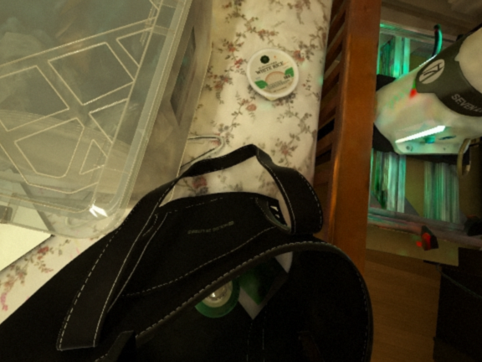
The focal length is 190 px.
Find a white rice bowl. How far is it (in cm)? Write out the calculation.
Pixel: (274, 77)
Edges: (253, 54), (291, 92)
Size in the image = sqrt((291 - 253)^2 + (92 - 54)^2) = 54 px
Actual size ≈ 13.6 cm
Distance from the camera = focal length * actual size / size in the image = 190 * 13.6 / 54 = 47.9 cm
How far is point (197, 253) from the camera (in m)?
0.259
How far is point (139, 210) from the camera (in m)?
0.228
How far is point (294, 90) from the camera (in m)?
0.508
